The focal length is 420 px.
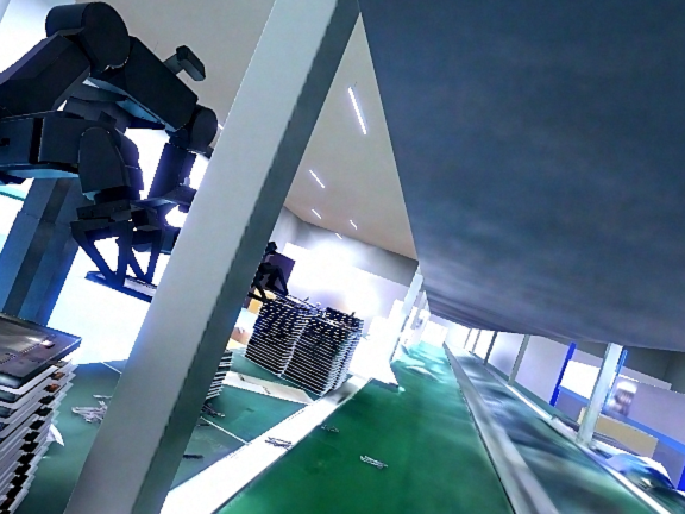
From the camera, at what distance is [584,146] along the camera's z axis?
445mm

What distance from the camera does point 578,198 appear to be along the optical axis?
0.574m

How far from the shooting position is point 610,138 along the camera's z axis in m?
0.414

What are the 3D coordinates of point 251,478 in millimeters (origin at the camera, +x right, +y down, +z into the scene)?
(-122, 295, 557)

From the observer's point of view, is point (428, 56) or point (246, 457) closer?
point (428, 56)

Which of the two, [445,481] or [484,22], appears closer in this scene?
[484,22]

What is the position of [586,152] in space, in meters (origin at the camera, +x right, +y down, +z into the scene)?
(0.249, -0.107, 0.454)

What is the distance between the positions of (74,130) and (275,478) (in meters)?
0.537

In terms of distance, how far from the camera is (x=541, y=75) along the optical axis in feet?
1.177

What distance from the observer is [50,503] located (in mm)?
370

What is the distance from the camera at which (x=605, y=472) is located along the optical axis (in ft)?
5.341

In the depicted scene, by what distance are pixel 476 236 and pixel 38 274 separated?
1.097 metres

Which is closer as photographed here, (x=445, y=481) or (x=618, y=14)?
(x=618, y=14)

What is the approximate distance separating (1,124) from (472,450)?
1.269m

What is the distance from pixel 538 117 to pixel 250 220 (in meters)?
0.299

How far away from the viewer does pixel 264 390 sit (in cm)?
94.9

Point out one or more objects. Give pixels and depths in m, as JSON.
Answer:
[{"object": "upright post", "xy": [222, 257], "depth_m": 0.298}, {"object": "white rail", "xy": [211, 501], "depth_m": 0.472}]

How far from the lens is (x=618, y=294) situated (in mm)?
1032
